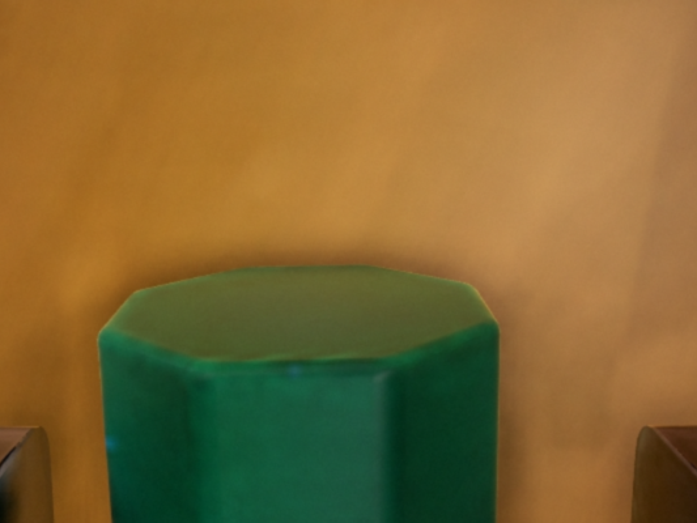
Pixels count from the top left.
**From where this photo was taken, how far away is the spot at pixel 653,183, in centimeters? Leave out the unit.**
10.8

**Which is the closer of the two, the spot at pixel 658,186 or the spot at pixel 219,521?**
spot at pixel 219,521

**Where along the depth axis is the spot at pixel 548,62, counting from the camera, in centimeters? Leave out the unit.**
10.5

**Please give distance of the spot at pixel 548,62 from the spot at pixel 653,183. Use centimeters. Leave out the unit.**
1.9

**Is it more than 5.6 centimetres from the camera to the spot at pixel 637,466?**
Yes

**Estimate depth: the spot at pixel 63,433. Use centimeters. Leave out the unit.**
11.4

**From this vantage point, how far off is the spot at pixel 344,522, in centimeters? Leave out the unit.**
7.5

